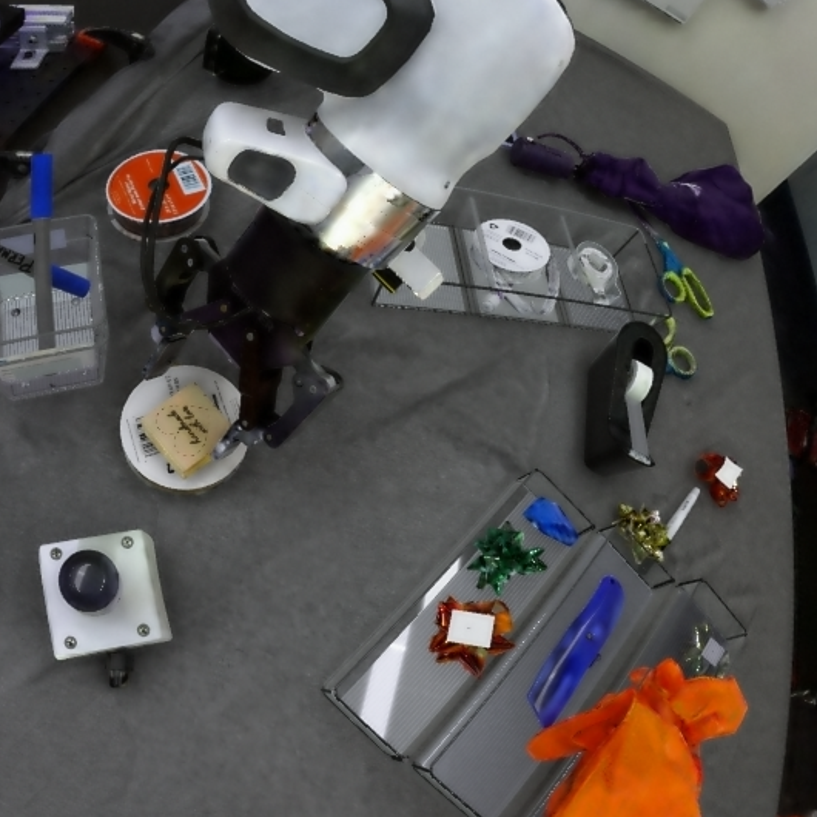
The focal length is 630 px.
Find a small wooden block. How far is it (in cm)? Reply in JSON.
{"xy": [201, 430], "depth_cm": 42.9}
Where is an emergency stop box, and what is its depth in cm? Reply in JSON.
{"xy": [80, 574], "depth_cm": 31.2}
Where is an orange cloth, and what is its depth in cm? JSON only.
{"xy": [623, 773], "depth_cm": 35.6}
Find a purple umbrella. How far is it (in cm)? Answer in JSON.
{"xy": [685, 207], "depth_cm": 74.9}
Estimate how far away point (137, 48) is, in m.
0.562
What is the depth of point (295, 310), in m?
0.339
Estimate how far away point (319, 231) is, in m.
0.301
